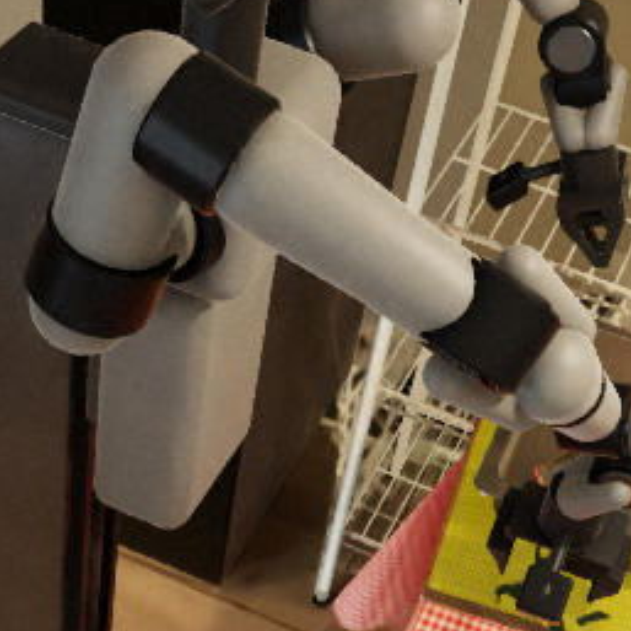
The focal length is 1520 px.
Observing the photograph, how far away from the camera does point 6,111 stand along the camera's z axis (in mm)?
1183

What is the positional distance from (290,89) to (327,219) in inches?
8.88

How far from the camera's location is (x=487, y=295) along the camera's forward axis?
986mm

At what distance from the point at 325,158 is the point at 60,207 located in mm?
192

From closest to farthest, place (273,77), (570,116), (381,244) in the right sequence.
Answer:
(381,244), (273,77), (570,116)

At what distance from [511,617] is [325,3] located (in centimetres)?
59.2

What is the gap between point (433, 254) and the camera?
0.98 meters

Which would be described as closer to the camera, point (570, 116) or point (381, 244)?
point (381, 244)

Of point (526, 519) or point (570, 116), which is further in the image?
point (570, 116)

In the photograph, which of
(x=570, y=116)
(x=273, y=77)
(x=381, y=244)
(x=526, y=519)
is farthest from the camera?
(x=570, y=116)

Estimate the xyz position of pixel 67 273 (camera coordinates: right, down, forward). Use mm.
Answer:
(-169, -28, 1048)

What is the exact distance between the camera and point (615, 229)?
157.9 cm

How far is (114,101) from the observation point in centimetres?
97.3

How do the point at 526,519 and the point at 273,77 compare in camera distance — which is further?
the point at 526,519

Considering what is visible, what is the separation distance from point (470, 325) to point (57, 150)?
38.4 cm

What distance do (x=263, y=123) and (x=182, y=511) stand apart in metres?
0.47

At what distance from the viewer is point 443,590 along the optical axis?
4.731ft

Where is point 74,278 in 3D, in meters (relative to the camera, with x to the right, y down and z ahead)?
(-0.164, -0.025, 1.047)

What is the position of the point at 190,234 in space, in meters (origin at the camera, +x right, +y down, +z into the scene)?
(-0.089, -0.057, 1.095)

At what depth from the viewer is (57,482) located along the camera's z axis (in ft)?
4.65

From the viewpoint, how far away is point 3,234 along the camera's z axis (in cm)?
126.3

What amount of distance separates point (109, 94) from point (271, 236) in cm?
13.3

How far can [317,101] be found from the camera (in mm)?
1180
